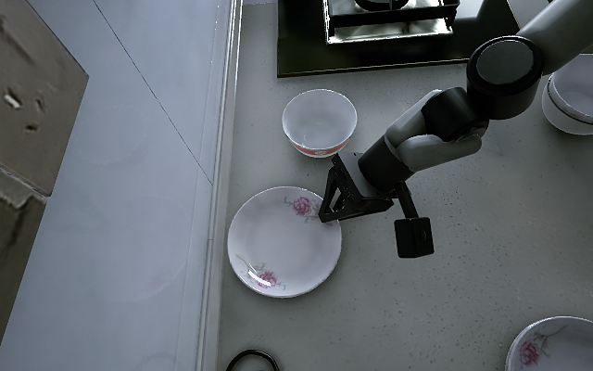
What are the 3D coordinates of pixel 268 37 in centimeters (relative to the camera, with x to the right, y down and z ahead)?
(-5.4, -28.4, 68.5)

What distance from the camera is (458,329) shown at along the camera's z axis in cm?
42.7

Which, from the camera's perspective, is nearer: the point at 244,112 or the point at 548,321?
the point at 548,321

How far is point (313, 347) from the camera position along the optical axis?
43.1 cm

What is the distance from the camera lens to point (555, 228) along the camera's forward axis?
472 mm

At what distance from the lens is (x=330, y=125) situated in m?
0.565

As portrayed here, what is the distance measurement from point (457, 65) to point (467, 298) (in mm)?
392

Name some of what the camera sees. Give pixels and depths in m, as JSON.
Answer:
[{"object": "black kitchen equipment", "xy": [447, 7], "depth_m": 0.587}, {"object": "white flower plate", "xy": [289, 266], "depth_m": 0.472}, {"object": "white bowl", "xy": [570, 127], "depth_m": 0.499}, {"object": "black power cord", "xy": [258, 353], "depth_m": 0.427}]

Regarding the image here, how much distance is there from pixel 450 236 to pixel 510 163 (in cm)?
15.2

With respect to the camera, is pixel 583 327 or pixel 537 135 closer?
pixel 583 327

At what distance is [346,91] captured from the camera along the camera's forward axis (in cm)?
60.8

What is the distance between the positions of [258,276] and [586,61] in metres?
0.557

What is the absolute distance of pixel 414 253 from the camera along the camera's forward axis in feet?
1.215

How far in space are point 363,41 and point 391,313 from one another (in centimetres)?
45.9

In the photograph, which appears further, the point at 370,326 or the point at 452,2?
the point at 452,2

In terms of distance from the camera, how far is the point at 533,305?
43.2 cm

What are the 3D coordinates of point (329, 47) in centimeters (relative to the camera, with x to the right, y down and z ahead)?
(6.0, -25.0, 64.6)

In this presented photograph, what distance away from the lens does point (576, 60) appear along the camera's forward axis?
514mm
